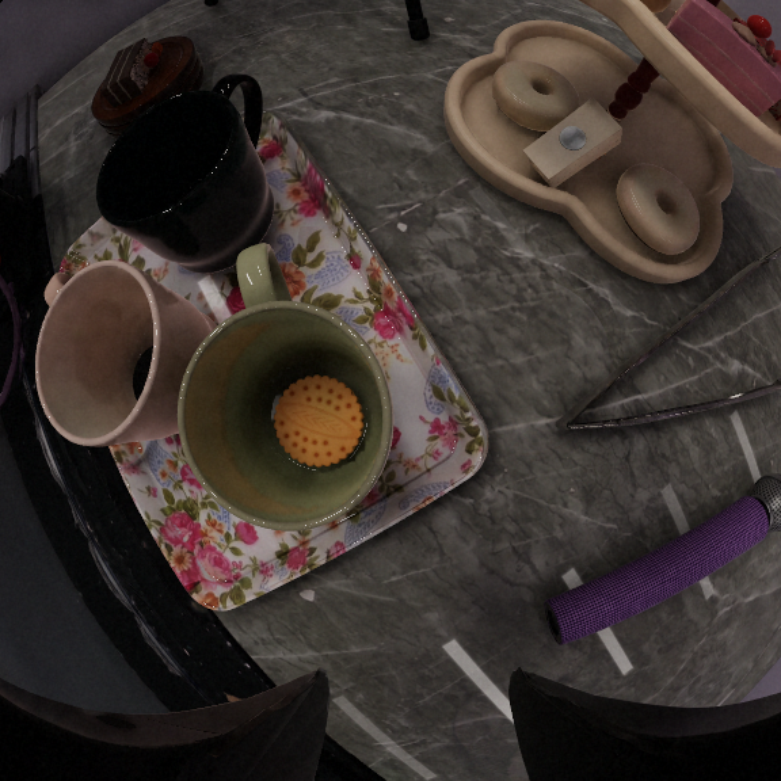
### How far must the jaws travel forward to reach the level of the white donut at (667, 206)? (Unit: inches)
about 7.1 inches

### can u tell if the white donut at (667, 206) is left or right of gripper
right

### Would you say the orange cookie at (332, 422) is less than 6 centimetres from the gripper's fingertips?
no

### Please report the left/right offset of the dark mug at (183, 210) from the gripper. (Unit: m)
left 0.109 metres

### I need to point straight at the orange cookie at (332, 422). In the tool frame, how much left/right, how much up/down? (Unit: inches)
left 1.8 inches, then up 1.1 inches

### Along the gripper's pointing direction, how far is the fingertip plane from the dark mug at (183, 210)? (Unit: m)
about 0.093 metres

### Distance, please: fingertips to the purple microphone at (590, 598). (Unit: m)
about 0.164 metres

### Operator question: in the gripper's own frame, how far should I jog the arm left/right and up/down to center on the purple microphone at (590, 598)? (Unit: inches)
right 4.2 inches, then down 3.1 inches

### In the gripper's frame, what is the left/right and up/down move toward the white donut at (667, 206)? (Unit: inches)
right 7.4 inches, then up 6.9 inches

